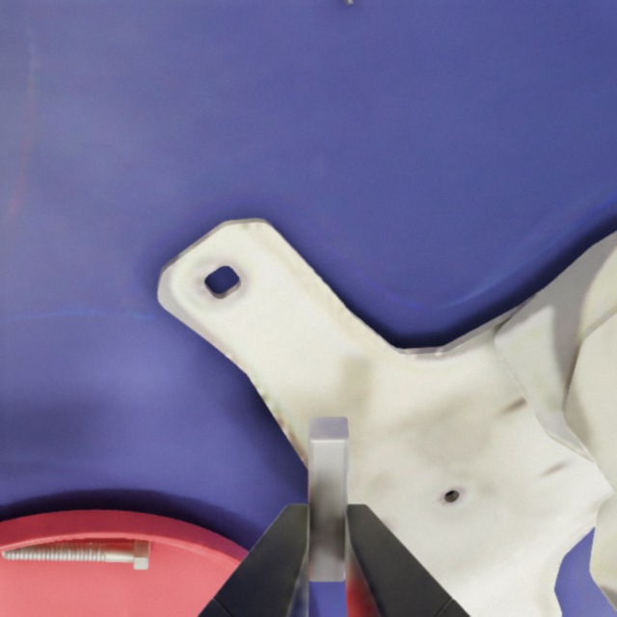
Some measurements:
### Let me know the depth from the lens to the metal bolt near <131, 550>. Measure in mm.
180

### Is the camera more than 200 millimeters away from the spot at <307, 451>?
no

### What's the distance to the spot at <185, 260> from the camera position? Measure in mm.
155

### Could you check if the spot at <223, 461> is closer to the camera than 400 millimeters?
yes

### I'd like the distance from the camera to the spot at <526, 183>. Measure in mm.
170

